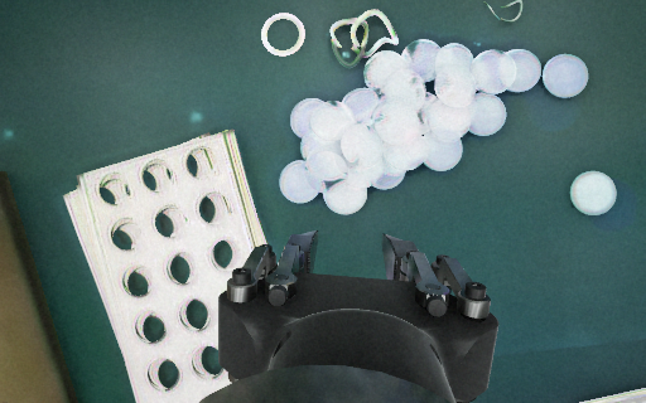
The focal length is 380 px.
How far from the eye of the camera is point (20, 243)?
28.8 cm

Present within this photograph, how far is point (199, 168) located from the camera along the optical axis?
0.288 metres

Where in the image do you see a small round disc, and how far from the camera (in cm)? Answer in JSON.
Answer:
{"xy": [589, 200], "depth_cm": 27.0}

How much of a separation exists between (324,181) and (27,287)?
0.766 feet

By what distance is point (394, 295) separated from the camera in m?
0.137

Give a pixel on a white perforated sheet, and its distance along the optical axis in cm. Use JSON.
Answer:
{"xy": [148, 200], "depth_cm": 28.3}

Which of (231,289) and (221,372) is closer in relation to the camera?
(231,289)

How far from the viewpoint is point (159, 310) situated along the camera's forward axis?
0.281 m

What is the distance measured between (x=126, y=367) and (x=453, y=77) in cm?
31.9

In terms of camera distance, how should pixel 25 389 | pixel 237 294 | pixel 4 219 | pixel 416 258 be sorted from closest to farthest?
1. pixel 237 294
2. pixel 416 258
3. pixel 25 389
4. pixel 4 219

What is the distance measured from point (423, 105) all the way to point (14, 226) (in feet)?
1.050

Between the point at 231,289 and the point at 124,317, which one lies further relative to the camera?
the point at 124,317

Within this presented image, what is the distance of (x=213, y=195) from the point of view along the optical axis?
0.942 feet

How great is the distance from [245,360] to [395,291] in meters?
0.058

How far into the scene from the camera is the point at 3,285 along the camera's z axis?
0.263 metres

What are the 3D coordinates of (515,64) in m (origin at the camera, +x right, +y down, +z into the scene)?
(0.138, -0.098, 0.273)

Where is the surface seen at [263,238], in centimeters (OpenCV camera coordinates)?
(-4.4, 2.7, 27.8)

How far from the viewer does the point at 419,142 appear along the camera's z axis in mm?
273

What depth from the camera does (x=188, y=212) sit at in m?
0.281
